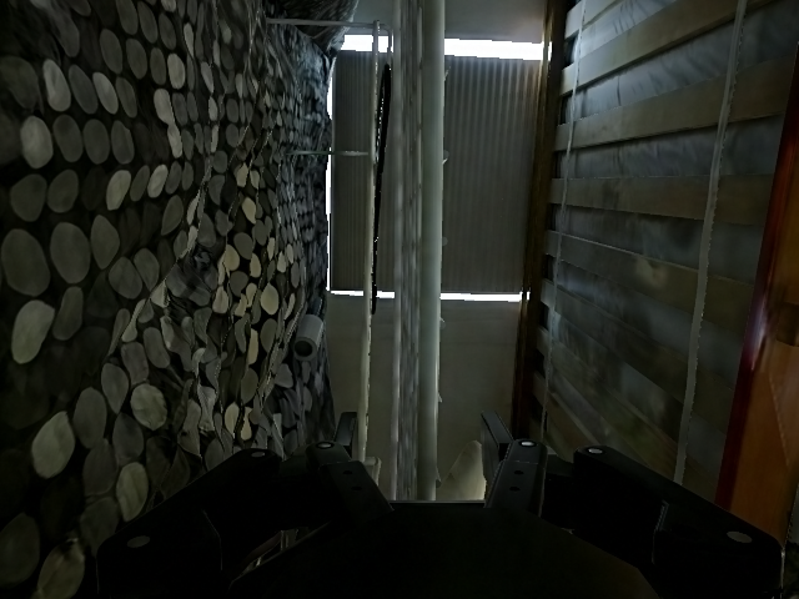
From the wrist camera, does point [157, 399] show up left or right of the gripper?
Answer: Left.
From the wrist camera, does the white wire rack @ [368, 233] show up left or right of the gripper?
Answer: Left.
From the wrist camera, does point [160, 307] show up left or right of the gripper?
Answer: Left.
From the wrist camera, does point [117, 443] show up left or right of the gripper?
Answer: Left.
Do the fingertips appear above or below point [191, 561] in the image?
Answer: The fingertips appear above point [191, 561] in the image.
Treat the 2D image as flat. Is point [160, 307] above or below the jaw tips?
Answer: In the 2D image, point [160, 307] is above the jaw tips.
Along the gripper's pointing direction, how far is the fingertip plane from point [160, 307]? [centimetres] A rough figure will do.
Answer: Roughly 18 cm ahead of the tips.
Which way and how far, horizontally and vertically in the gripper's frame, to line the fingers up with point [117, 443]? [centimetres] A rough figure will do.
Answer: You'd move 17 cm to the left and 4 cm down.
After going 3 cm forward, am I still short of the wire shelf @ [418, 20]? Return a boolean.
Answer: True
